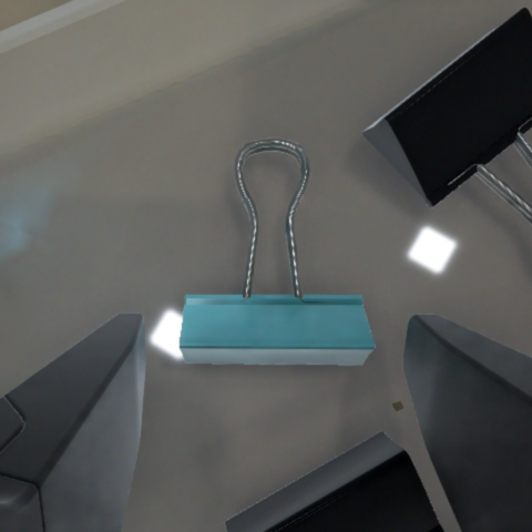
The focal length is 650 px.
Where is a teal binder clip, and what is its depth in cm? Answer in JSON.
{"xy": [242, 331], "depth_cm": 10.9}
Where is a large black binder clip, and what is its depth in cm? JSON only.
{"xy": [488, 88], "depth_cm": 11.4}
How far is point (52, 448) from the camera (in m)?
0.06
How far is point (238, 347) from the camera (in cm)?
10.6
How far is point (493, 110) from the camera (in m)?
0.12
